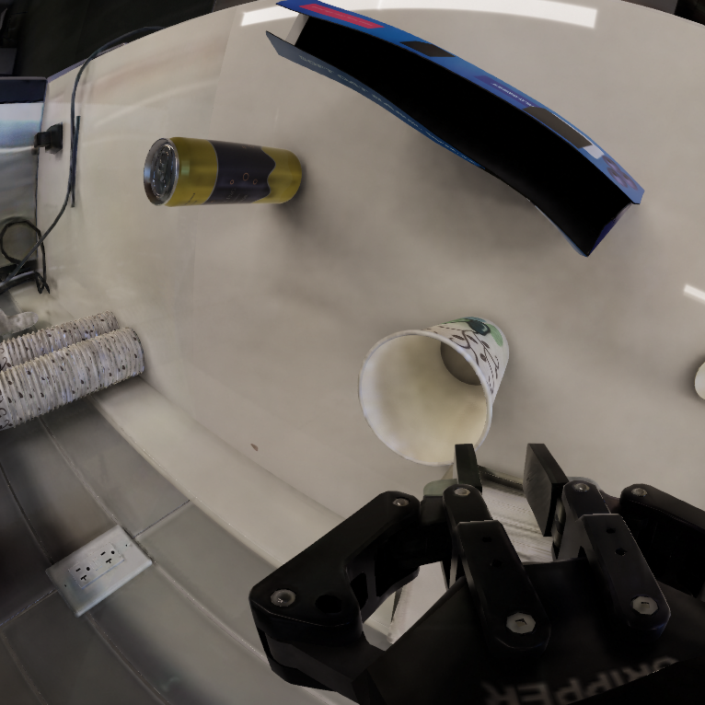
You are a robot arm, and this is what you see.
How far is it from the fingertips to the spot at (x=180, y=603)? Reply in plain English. The spot at (x=180, y=603) is 383 millimetres away.
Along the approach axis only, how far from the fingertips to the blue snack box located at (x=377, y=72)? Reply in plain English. 133 millimetres more.
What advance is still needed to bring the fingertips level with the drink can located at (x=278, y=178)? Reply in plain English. 201 millimetres ahead.
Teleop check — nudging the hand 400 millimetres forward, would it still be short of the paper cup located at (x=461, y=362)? no
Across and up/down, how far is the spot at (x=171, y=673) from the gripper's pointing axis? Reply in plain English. To line the gripper up with the spot at (x=171, y=673) in its own frame, it should move 258 millimetres to the left and 262 millimetres down.
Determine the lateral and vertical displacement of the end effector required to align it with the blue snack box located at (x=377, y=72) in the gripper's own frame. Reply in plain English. Shift 64 millimetres to the left and 231 millimetres up.
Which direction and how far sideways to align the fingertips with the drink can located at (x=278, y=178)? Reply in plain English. About 162 millimetres to the left, I think.
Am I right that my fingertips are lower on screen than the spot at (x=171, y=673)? No.
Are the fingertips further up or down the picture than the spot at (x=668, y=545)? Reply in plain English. In the picture, the fingertips appear further up.
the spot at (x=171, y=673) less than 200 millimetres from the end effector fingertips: no
